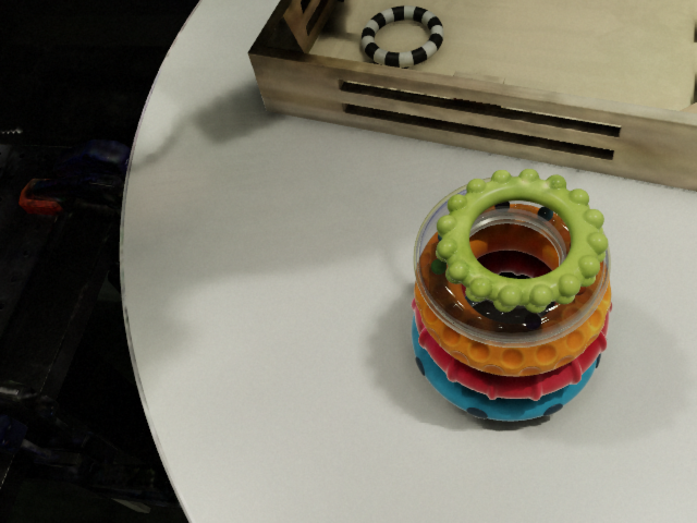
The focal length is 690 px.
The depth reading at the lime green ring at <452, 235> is 28.5cm.
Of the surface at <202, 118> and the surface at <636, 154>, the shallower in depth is the surface at <636, 154>.
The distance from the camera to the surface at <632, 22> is 49.0cm.
